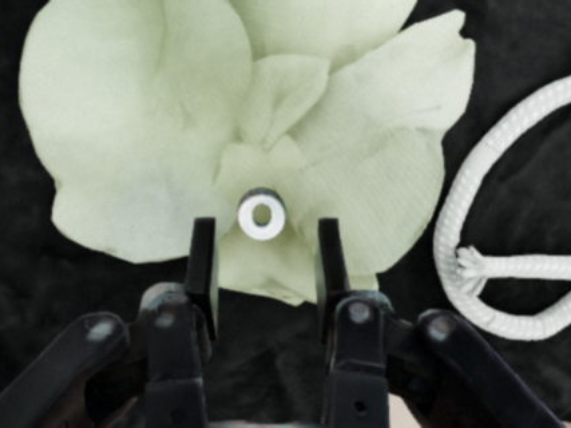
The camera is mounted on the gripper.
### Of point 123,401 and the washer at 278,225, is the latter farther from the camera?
Yep

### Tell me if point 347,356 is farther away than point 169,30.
Nope

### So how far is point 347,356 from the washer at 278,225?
I'd say 9.1 centimetres.

